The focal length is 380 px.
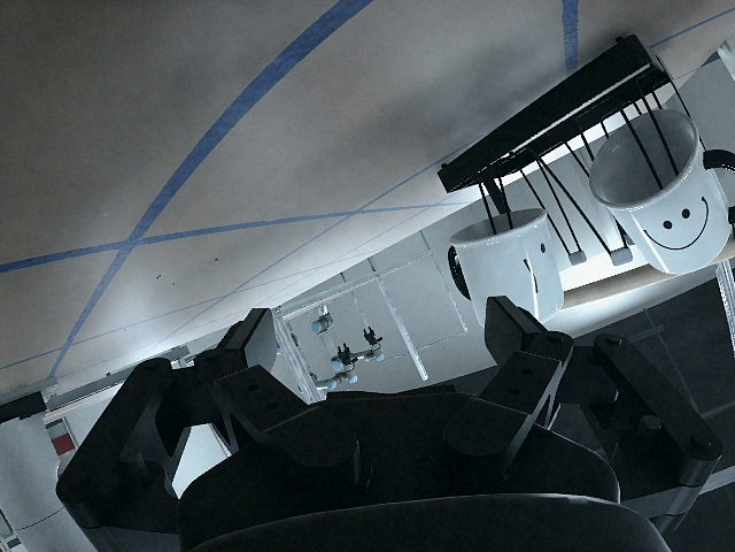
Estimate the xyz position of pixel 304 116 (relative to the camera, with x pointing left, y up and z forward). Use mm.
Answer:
(27, 68, 152)

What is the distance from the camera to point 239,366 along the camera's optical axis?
9.8 cm

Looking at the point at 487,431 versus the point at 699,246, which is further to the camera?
the point at 699,246

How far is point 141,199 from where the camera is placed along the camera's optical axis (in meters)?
0.146

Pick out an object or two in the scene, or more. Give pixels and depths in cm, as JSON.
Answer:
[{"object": "black metal cup rack", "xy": [512, 132], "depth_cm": 27.1}]

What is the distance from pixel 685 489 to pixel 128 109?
0.170 meters

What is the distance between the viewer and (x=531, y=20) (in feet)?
0.444

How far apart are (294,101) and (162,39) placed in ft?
0.221

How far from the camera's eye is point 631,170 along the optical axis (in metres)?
0.251

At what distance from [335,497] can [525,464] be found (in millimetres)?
35

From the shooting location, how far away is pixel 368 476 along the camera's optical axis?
0.060 meters

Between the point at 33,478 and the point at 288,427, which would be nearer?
the point at 288,427

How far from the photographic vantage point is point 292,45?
10.2 centimetres

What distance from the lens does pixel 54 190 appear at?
3.99 inches

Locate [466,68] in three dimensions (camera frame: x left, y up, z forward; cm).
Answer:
(-4.9, 10.3, 16.6)

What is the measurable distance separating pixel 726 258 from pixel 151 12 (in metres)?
0.382

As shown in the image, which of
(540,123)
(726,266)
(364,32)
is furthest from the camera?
(726,266)

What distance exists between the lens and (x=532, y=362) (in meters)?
0.083
